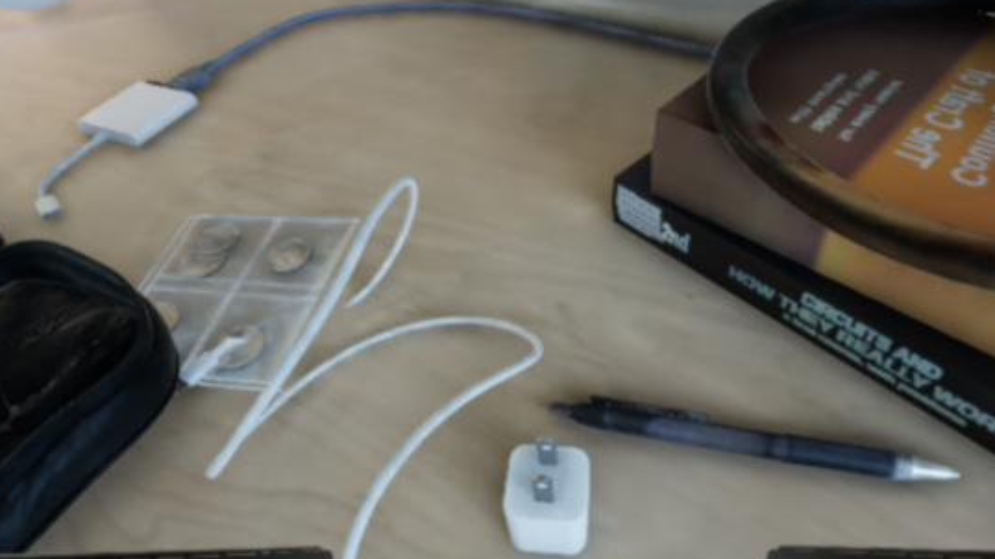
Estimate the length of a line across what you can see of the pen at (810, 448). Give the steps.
Actual span ≈ 14.6 cm
Endpoints: (549, 403), (959, 475)
Span in the image = √((959 - 549)² + (475 - 403)²) = 416 px
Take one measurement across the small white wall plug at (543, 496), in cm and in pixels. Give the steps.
Actual span ≈ 2.6 cm
Endpoints: (505, 496), (587, 496)
Span in the image = 587 - 505 = 82 px
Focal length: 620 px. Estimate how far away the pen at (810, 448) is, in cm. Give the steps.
Distance from the camera = focal length × actual span / span in the image = 620 × 14.6 / 416 = 21.8 cm
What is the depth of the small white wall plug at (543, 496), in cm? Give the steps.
Distance from the camera = focal length × actual span / span in the image = 620 × 2.6 / 82 = 19.7 cm
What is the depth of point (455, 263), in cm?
31.1
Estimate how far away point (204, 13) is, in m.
0.541
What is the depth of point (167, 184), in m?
0.374
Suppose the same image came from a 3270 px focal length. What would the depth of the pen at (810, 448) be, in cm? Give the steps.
Distance from the camera = focal length × actual span / span in the image = 3270 × 14.6 / 416 = 114.8 cm
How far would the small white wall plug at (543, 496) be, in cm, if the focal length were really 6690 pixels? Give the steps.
Distance from the camera = focal length × actual span / span in the image = 6690 × 2.6 / 82 = 212.1 cm
